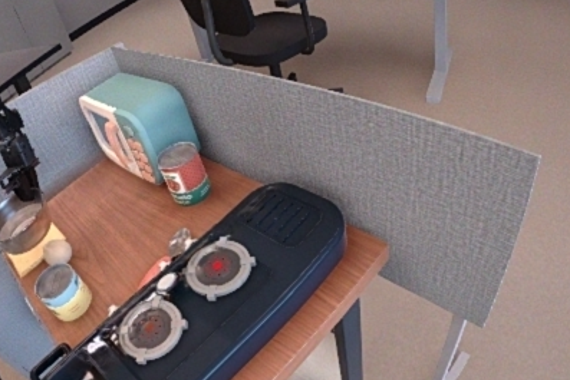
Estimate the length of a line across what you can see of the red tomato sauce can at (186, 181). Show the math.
Physical span ≈ 6.1 cm
Opposite edges: (170, 190), (205, 173)
Apparent span = √((205 - 170)² + (190 - 173)²) = 39 px
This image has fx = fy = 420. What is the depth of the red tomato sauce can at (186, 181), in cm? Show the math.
Depth = focal length × physical span / apparent span = 420 × 6.1 / 39 = 65.7 cm
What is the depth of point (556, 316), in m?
1.032
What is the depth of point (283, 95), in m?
0.512
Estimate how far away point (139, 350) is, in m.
0.439
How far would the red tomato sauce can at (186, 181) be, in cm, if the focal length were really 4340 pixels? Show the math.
Depth = focal length × physical span / apparent span = 4340 × 6.1 / 39 = 678.8 cm
